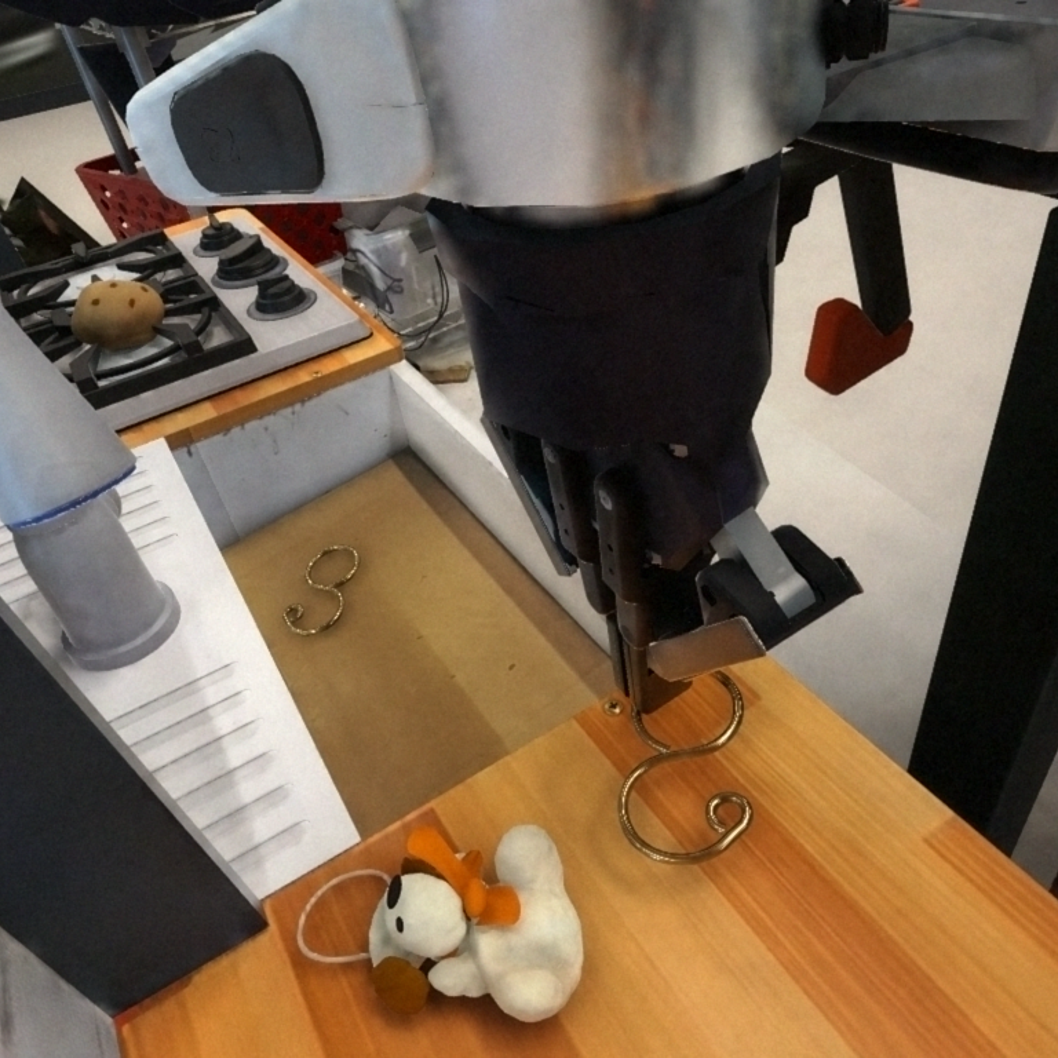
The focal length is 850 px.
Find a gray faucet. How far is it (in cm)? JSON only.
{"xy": [105, 610], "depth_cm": 35.6}
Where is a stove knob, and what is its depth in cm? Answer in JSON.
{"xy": [230, 263], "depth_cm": 64.3}
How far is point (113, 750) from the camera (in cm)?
20.5
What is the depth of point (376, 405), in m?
0.58
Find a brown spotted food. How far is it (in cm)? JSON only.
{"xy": [112, 301], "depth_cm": 54.3}
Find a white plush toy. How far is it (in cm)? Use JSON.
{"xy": [536, 970], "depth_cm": 22.1}
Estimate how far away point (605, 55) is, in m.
0.12
